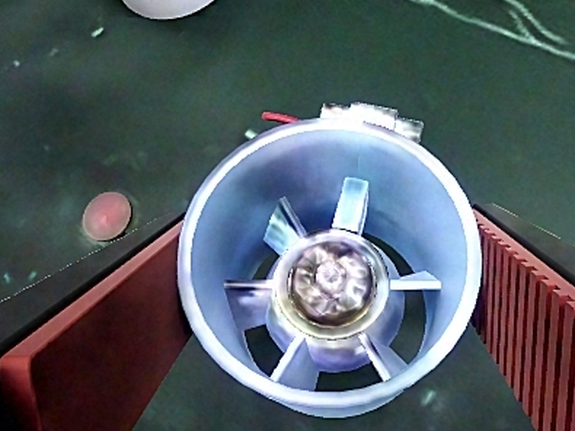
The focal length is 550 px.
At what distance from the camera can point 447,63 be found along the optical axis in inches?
8.10

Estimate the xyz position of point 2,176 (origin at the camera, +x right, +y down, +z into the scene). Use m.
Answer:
(-0.115, -0.015, 0.241)

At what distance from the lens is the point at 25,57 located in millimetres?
262

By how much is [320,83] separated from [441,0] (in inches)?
2.27

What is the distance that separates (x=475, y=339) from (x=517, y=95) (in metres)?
0.089

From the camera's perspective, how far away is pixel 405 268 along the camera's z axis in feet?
0.599

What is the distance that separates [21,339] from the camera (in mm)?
60

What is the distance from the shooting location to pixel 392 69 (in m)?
0.211

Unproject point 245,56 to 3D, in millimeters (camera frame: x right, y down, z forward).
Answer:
(-16, -64, 231)

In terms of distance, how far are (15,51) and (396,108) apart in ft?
0.572

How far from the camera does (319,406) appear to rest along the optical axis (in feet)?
0.302

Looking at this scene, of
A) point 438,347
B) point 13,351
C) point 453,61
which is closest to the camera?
point 13,351

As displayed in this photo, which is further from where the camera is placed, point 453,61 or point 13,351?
point 453,61

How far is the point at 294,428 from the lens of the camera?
174 millimetres

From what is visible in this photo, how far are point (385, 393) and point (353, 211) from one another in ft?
0.153

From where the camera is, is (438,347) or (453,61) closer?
(438,347)

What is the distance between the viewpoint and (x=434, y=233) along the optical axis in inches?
4.75
